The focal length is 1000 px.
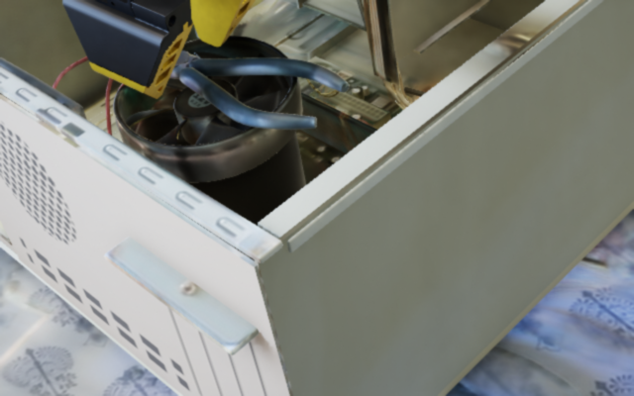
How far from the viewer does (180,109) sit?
0.545m

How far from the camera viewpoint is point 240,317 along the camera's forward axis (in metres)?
0.383

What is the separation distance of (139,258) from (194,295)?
0.115 feet

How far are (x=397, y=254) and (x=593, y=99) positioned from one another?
13.9 centimetres

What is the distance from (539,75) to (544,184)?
0.215 ft

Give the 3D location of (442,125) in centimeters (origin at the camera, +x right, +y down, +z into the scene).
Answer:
(4.9, -2.8, 39.1)

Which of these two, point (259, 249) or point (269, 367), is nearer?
point (259, 249)

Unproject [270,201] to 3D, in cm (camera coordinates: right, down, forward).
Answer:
(-2.5, 0.2, 55.5)

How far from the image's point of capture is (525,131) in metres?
0.442

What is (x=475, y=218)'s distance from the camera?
1.448ft

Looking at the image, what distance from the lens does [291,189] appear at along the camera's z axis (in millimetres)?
566

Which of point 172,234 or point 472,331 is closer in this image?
point 172,234

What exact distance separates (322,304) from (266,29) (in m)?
0.389

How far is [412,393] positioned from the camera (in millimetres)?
466

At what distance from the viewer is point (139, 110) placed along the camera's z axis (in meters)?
0.576

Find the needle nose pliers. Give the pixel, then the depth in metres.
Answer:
[186, 70], 0.542 metres

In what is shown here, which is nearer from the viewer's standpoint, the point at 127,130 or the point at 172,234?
the point at 172,234

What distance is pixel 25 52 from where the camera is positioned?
2.150 feet
